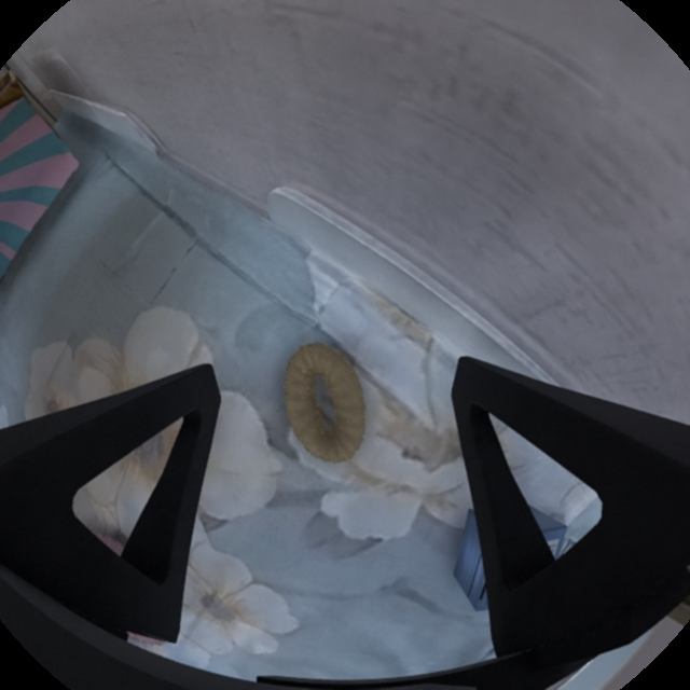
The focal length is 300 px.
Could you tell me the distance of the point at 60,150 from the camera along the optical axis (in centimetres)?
11.8

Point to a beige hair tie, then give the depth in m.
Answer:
(305, 429), 0.109 m

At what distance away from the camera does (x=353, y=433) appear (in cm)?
10.9

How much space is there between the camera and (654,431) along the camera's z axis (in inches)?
0.94

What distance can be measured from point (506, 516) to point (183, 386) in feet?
0.274

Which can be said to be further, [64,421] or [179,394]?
[179,394]

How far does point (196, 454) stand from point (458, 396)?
0.075m

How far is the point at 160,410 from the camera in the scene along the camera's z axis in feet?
0.187

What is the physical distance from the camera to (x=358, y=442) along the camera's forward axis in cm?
11.1

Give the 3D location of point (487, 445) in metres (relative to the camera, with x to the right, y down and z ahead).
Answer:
(0.036, 0.025, 0.068)

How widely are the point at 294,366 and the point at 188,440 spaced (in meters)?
0.051

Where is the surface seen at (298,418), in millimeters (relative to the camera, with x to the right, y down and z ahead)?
(-17, 27, 110)

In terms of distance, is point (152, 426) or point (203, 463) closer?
point (152, 426)

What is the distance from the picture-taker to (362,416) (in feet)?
0.371

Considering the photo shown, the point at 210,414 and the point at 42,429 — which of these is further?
the point at 210,414

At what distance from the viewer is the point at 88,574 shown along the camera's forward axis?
2.7cm

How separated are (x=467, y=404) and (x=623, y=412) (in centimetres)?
4.5

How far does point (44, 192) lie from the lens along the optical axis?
124mm
